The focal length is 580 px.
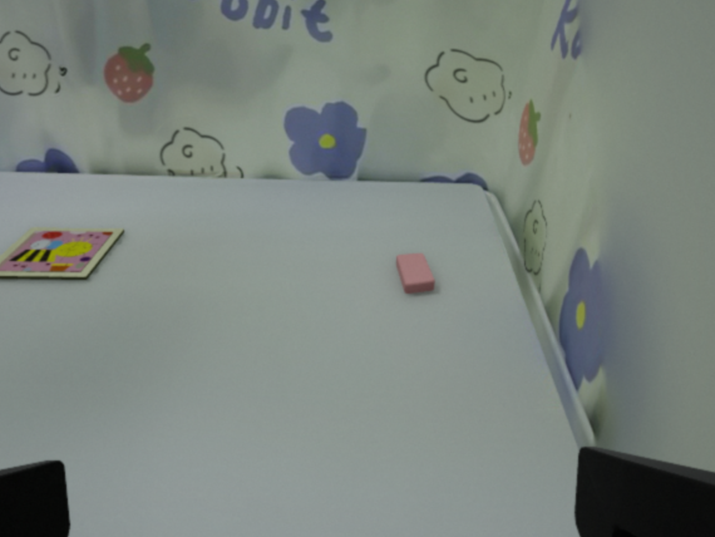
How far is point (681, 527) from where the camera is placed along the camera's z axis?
0.068 m

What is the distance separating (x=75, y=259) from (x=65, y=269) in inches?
0.81

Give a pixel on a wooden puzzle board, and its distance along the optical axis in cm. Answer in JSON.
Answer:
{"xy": [98, 259], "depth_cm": 61.9}

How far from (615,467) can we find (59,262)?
63.4cm

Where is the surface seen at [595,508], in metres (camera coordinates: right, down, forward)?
(0.038, 0.038, 0.092)

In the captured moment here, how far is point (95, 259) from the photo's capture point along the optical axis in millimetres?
619

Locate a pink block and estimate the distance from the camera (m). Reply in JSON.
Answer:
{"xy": [410, 279], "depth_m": 0.578}

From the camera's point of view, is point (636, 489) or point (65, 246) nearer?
point (636, 489)

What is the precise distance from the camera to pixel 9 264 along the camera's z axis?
60.8 cm

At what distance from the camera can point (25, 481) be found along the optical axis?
90mm

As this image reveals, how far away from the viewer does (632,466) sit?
79 mm

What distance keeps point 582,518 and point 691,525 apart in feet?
0.110

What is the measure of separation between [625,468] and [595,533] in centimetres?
1.8

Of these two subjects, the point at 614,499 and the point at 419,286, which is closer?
the point at 614,499

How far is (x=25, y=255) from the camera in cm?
62.4

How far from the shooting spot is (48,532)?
0.097 m

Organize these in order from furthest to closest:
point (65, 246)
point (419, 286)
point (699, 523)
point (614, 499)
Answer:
point (65, 246) → point (419, 286) → point (614, 499) → point (699, 523)

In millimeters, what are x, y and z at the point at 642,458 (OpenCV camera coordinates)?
(41, 27, 83)

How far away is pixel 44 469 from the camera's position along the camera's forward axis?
96mm
